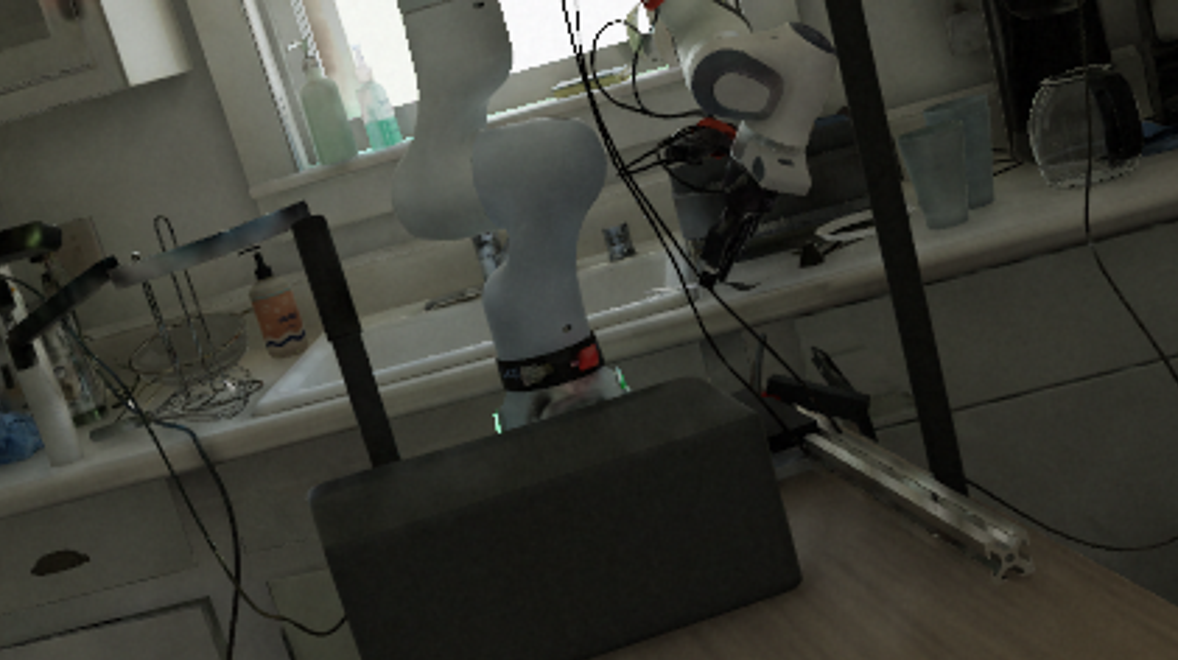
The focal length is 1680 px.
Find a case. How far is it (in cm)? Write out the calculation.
Pixel: (575, 585)
Edge pixels: (344, 607), (774, 464)
Apparent size = sqrt((774 - 344)^2 + (607 - 464)^2) = 453 px
True size ≈ 40.3 cm
Depth = focal length * true size / apparent size = 1680 * 40.3 / 453 = 149.5 cm
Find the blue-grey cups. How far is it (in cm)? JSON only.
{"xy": [935, 180], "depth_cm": 221.5}
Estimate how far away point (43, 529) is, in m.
2.354
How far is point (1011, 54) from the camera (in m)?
2.538
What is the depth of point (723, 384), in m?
2.248
